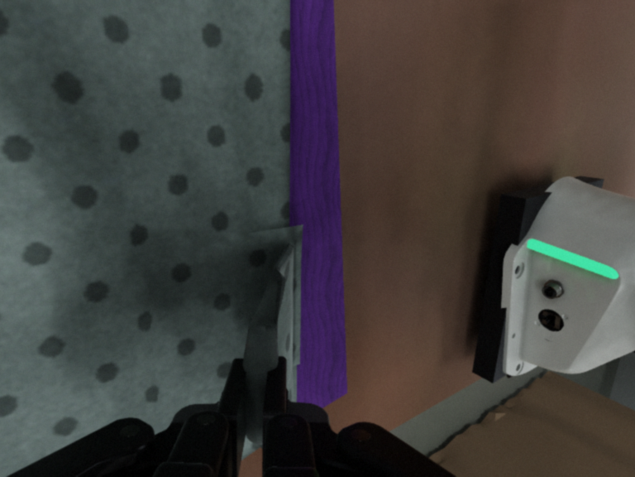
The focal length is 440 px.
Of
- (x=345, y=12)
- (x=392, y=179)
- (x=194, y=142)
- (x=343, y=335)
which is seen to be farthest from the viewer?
(x=392, y=179)

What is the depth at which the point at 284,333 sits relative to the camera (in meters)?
0.19

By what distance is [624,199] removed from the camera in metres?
0.44

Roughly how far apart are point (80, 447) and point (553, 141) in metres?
0.57

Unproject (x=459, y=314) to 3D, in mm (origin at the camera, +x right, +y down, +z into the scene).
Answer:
(156, 84, 504)

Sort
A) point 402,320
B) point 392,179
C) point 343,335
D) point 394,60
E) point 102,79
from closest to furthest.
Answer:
point 102,79 → point 343,335 → point 394,60 → point 392,179 → point 402,320

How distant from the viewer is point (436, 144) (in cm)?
39.8

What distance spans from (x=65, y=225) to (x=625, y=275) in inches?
16.81

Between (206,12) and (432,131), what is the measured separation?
0.887 feet

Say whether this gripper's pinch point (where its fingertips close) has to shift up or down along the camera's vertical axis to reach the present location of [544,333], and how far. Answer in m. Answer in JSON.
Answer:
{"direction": "down", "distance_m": 0.042}

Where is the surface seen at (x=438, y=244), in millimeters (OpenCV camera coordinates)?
(118, 6, 442)

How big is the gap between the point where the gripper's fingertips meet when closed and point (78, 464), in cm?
7.4

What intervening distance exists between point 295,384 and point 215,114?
5.93 inches

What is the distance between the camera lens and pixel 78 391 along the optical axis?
16.5cm

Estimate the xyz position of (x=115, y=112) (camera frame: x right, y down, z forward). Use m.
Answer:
(-0.071, -0.044, 0.148)

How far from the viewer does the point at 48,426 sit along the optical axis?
0.16m

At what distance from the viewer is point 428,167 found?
400mm

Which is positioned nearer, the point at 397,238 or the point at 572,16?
the point at 397,238

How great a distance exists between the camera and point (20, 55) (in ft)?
0.41

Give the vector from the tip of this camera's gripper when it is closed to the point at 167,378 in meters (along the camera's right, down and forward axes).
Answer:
(-0.046, 0.008, 0.029)

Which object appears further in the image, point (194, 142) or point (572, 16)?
point (572, 16)

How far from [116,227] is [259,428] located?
0.09m

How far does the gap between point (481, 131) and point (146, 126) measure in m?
0.36

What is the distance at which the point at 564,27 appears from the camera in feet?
1.58

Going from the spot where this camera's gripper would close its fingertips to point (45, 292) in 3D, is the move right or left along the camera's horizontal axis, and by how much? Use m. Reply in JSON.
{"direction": "left", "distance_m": 0.076}

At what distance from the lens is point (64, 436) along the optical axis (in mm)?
166

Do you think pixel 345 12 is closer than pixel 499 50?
Yes
